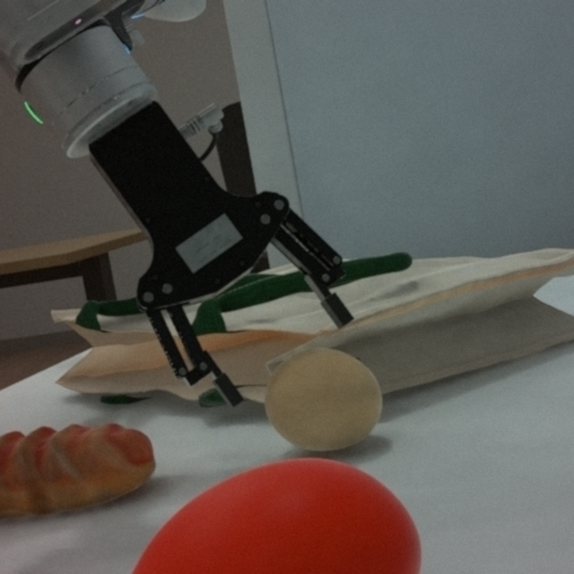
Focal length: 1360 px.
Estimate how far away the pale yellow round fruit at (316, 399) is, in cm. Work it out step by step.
Actual size: about 5.7 cm
Endpoints: (264, 399), (381, 399)
Size in the image = 381 - 264 = 117 px
Depth = focal length * actual size / size in the image = 1360 * 5.7 / 117 = 66.3 cm
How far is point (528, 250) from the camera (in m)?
1.42
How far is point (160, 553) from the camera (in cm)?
37.5
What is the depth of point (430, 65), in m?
1.40
